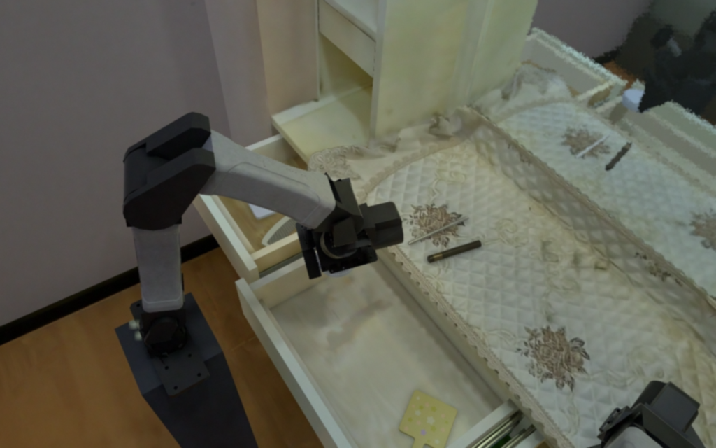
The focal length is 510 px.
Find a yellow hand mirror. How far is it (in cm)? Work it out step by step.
Pixel: (421, 417)
Edges: (404, 414), (449, 433)
Apparent size = √((449 − 404)² + (433 − 414)²) = 49 px
Physical size ≈ 8.7 cm
Distance from the camera = focal length × physical size / apparent size = 510 × 8.7 / 49 = 90.6 cm
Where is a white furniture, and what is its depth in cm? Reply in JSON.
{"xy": [341, 29], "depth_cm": 108.6}
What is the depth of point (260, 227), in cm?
120.3
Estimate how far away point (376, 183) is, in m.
1.132
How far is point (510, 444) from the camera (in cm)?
87.5
